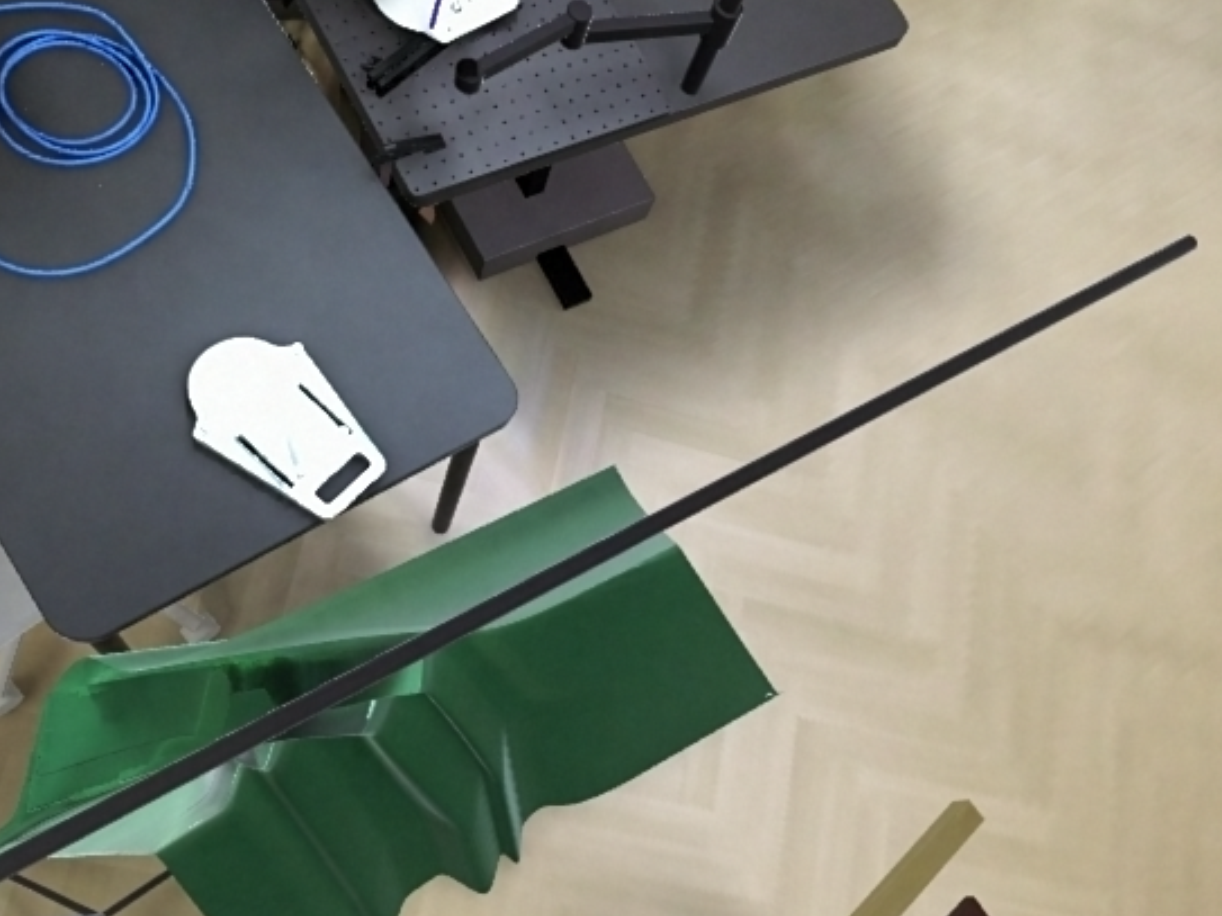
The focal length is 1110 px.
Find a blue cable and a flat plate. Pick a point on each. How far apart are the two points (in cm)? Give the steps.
Blue cable: pixel (86, 37), depth ≈ 158.5 cm
Flat plate: pixel (255, 412), depth ≈ 148.0 cm
Gap across the image ≈ 61.6 cm
Depth gap = 158.5 − 148.0 = 10.5 cm
Total distance = √(gap across the image² + depth gap²) = √(61.6² + 10.5²) = 62.5 cm
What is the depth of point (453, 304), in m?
1.621
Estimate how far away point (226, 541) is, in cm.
144.5
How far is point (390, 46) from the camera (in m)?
1.699
